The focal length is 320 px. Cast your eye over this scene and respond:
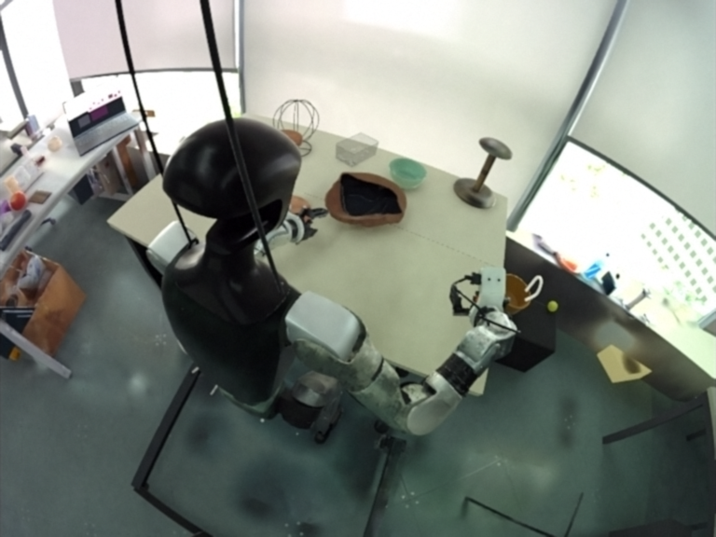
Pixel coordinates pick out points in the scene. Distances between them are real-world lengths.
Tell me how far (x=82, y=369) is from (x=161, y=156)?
1.347 meters

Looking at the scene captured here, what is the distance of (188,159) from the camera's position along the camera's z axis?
227 mm

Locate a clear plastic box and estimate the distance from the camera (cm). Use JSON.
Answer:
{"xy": [343, 150], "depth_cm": 105.2}

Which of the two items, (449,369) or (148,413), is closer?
(449,369)

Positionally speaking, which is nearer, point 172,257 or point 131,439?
point 172,257

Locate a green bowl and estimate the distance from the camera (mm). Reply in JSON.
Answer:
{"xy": [408, 175], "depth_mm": 1082}

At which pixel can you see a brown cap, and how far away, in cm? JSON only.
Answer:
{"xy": [359, 207], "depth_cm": 94.1}

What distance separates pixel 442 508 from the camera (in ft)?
3.487

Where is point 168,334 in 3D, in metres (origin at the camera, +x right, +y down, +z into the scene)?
(-0.966, 0.335, 1.388)

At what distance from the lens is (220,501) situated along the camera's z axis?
38.31 inches

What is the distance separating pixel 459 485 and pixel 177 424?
128.7 centimetres

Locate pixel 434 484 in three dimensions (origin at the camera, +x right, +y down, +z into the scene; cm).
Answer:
(33.6, 94.4, 113.3)

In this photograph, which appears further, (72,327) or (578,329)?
(578,329)

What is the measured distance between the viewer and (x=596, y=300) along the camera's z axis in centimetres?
142.4

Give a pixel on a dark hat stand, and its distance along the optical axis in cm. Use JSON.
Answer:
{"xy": [473, 194], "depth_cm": 106.2}

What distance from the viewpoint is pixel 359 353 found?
1.228ft

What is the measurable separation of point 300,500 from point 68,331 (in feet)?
5.121

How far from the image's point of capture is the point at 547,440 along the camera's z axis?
1.274 m

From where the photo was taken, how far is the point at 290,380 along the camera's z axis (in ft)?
4.456

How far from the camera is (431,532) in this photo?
3.250 ft

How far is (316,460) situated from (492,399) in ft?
2.958
